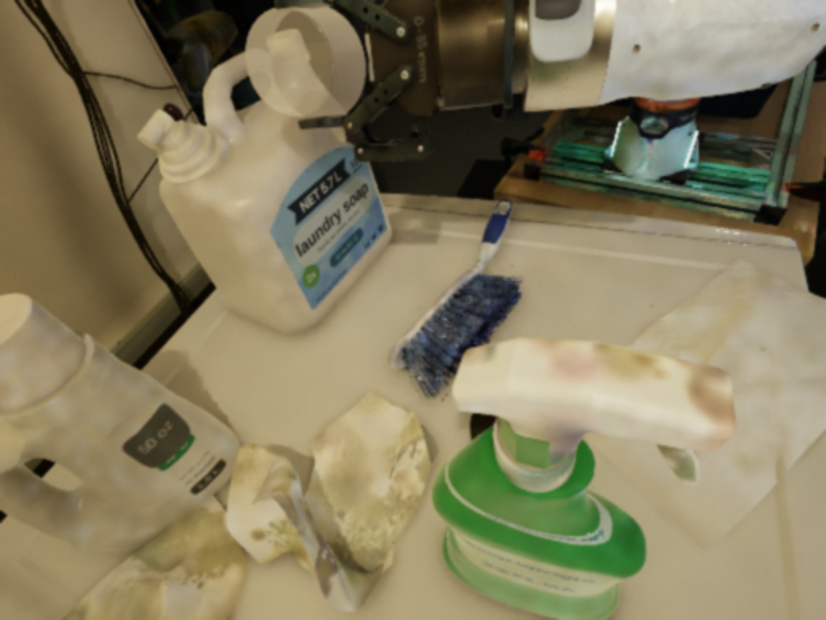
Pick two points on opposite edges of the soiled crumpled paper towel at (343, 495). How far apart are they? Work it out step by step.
Actual span ≈ 15.1 cm
Edges: (242, 447), (406, 526)
Apparent span = √((406 - 242)² + (526 - 447)²) = 182 px
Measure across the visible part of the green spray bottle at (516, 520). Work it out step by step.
Actual span ≈ 10.7 cm
Edges: (434, 507), (645, 541)
Apparent span = √((645 - 434)² + (541 - 507)²) = 214 px
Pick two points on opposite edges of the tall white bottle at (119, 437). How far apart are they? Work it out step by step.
Actual span ≈ 14.1 cm
Edges: (54, 537), (156, 381)
Apparent span = √((156 - 54)² + (537 - 381)²) = 186 px
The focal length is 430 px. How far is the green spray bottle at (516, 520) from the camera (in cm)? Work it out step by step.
Depth = focal length × actual span / apparent span = 430 × 10.7 / 214 = 21.5 cm
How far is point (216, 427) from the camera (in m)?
0.394
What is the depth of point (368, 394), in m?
0.435
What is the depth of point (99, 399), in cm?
28.6
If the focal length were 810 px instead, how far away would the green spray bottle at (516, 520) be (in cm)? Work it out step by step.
Depth = focal length × actual span / apparent span = 810 × 10.7 / 214 = 40.5 cm
